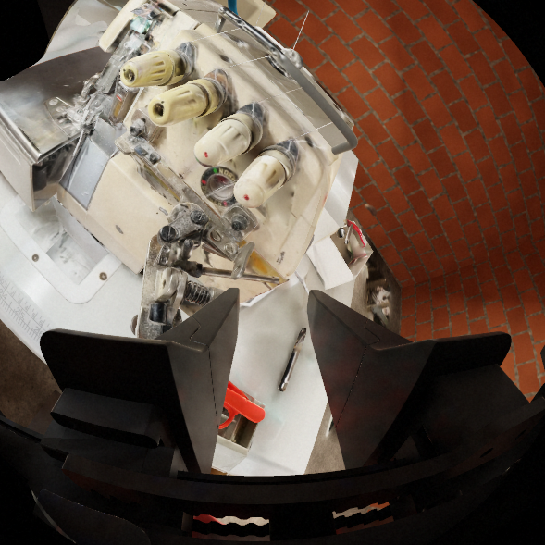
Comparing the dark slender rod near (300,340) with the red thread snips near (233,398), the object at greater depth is the dark slender rod.
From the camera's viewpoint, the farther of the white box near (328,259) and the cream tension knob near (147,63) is the white box.
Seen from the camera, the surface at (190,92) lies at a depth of 0.101 m.
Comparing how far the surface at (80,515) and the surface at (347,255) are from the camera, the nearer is the surface at (80,515).
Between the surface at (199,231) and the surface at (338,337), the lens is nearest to the surface at (338,337).
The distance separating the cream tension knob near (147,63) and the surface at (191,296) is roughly 0.122 m.
